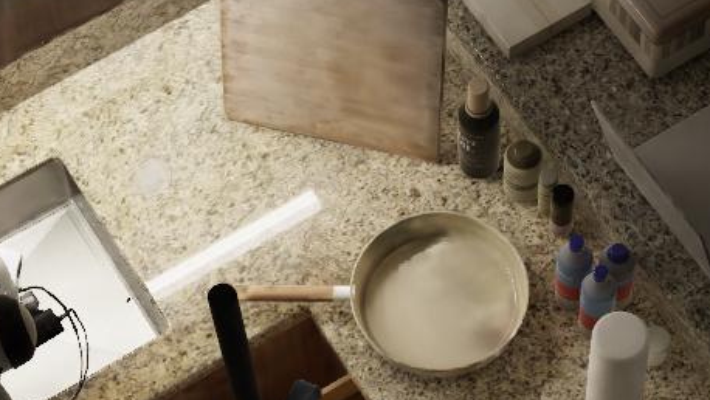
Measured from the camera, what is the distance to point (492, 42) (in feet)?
12.833

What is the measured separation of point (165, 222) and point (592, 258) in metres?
0.727

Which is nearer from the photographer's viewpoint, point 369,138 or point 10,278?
point 10,278

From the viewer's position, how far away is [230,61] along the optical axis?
3.890 m

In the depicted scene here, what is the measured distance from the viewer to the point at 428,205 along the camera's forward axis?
390.5 centimetres

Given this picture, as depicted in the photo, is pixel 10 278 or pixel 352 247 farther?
pixel 352 247

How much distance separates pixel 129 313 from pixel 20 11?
847mm

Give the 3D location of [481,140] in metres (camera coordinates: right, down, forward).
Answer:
(0.205, -0.097, 3.806)

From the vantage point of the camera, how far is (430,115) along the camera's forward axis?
3855mm

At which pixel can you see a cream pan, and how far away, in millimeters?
[465,309], 3804 millimeters

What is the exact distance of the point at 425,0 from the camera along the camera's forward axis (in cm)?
366.3

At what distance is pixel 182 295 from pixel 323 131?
1.220 feet

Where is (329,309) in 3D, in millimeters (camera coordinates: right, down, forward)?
(-42, 178, 3822)

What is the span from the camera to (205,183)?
394.7 centimetres

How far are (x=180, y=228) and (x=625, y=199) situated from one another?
0.739 m

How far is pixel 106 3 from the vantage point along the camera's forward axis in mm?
3403

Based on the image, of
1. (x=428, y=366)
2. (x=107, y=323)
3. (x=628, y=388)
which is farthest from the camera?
(x=107, y=323)

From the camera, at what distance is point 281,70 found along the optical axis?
387.2cm
